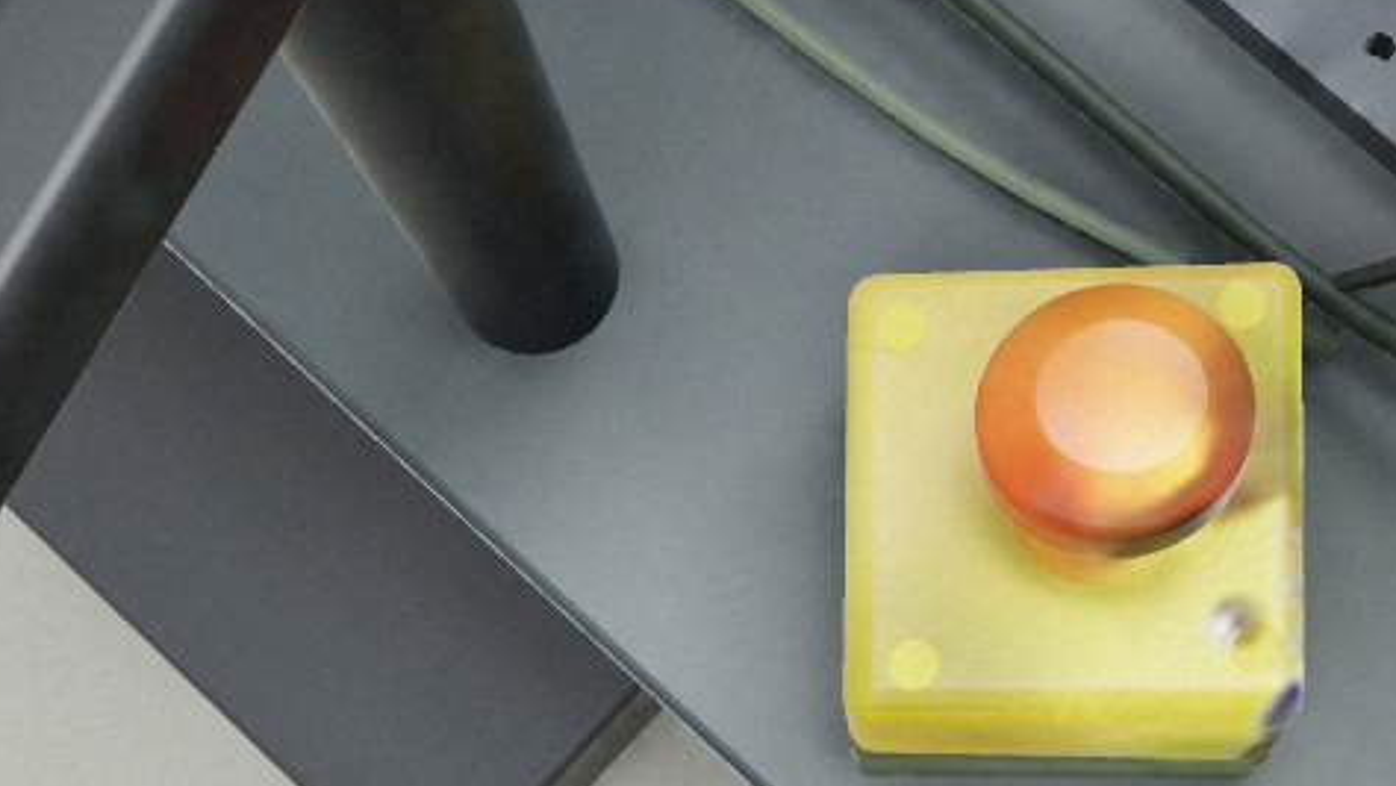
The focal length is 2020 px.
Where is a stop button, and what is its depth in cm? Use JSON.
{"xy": [1088, 551], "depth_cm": 28.4}
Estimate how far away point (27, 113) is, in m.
0.20
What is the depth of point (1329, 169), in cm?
37.7
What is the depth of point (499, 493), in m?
0.37
